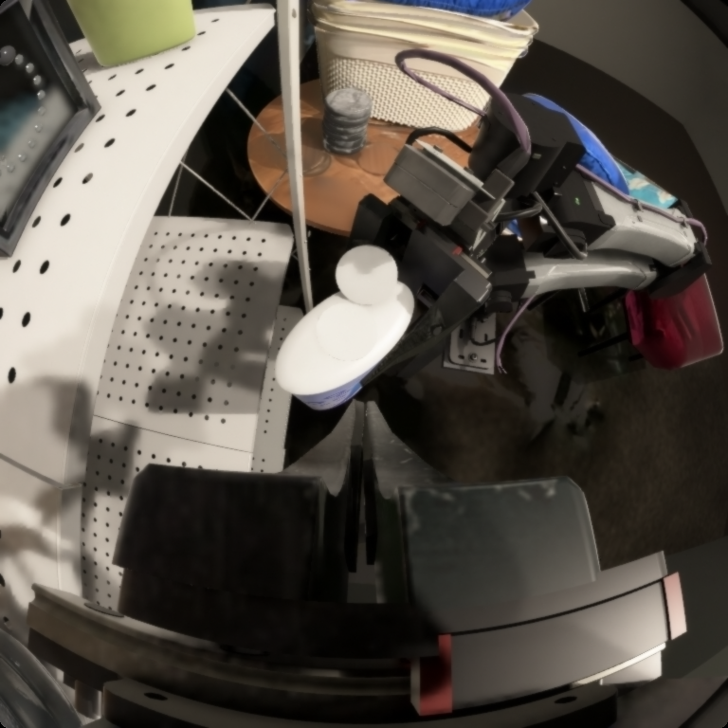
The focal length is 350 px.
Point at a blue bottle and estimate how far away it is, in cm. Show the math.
Position in the image: (358, 321)
Endpoints: (300, 399), (395, 262)
Apparent size = √((395 − 300)² + (399 − 262)²) = 167 px
Real size ≈ 10.7 cm
Depth = focal length × real size ÷ apparent size = 350 × 10.7 ÷ 167 = 22.4 cm
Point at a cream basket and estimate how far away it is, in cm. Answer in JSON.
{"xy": [520, 27], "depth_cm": 33.6}
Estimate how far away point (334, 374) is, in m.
0.214
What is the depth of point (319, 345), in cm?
21.6
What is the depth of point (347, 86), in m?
0.514
